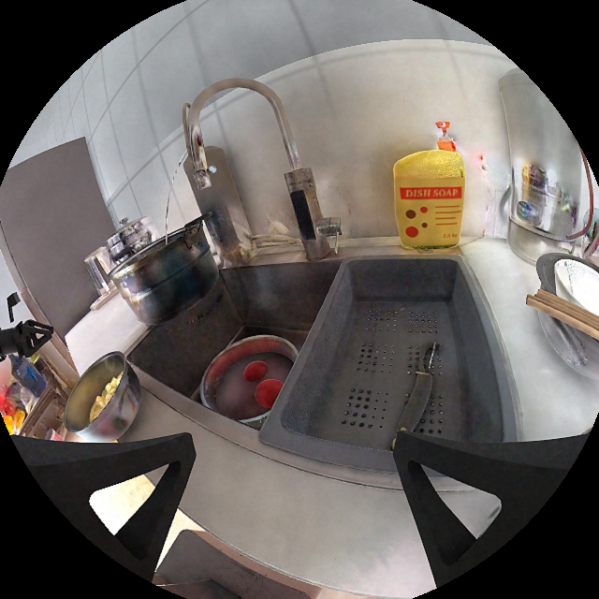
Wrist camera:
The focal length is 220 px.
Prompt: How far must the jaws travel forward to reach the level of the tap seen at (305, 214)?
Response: 0.336 m

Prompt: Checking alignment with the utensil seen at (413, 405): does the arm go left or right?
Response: right

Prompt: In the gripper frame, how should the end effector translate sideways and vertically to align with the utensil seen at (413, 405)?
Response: 0.142 m right, 0.065 m down

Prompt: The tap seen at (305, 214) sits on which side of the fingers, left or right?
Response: right

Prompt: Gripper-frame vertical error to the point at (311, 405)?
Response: 0.072 m down

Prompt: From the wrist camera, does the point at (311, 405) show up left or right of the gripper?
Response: right

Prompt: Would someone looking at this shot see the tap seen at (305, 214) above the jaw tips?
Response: yes

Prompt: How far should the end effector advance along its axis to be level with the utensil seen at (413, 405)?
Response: 0.148 m

